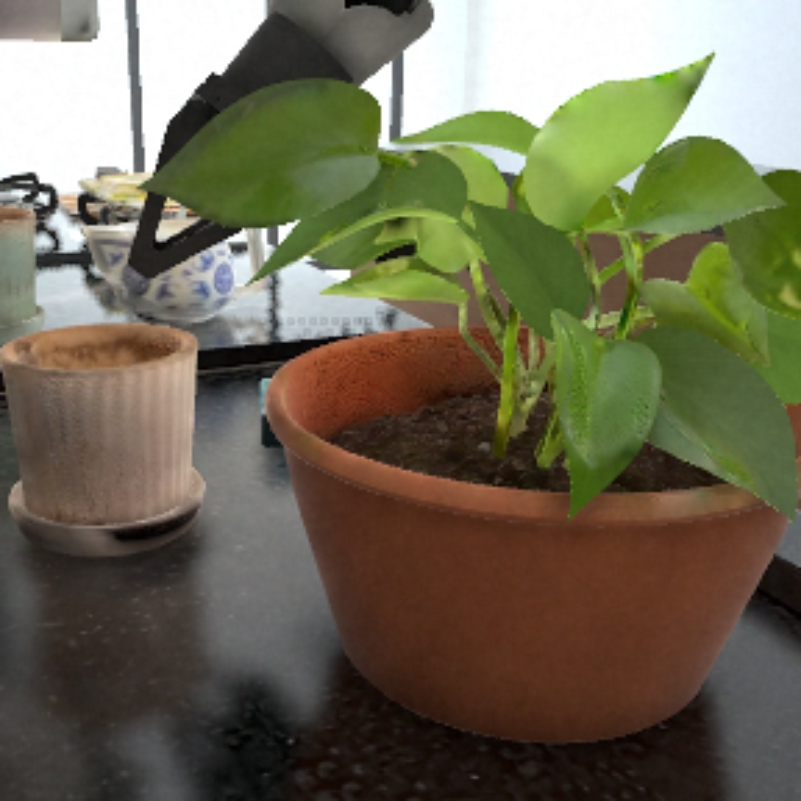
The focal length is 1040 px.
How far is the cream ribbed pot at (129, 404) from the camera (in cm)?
51.4
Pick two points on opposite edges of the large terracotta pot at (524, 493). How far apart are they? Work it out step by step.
Actual size ≈ 21.9 cm
Edge pixels: (452, 119), (703, 679)
Apparent size = √((703 − 452)² + (679 − 119)²) = 614 px
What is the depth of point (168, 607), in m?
0.469
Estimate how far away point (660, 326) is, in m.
0.341
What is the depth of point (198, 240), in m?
0.529
